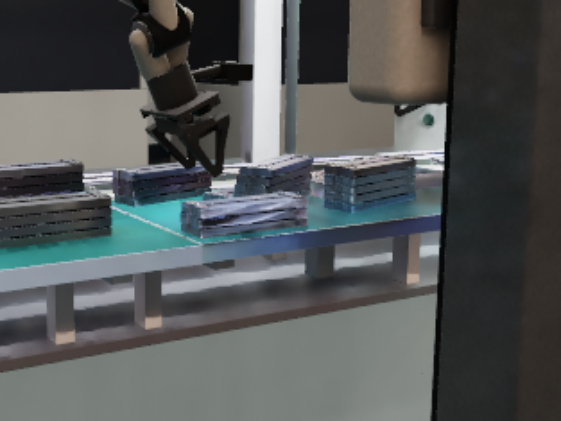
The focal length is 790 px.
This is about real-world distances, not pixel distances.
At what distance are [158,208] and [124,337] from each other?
21.2 centimetres

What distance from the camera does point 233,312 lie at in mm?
1358

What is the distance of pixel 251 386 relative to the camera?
4.512ft

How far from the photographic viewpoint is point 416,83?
2.759ft

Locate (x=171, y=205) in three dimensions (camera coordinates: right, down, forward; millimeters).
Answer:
(-168, -8, 1203)

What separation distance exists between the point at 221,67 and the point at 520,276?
435mm

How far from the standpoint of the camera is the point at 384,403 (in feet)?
5.14

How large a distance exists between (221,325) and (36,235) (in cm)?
45.4

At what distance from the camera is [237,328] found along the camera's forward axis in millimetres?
1330

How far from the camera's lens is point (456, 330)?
847 mm

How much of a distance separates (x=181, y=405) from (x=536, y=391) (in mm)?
648

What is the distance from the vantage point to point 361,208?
3.937 feet

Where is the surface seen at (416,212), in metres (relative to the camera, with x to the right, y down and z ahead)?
(0.190, 0.001, 1.207)

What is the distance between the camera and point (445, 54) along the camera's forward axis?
0.85 m

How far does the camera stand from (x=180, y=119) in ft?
3.04

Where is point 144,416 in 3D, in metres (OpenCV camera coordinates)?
(-0.218, 0.328, 1.258)
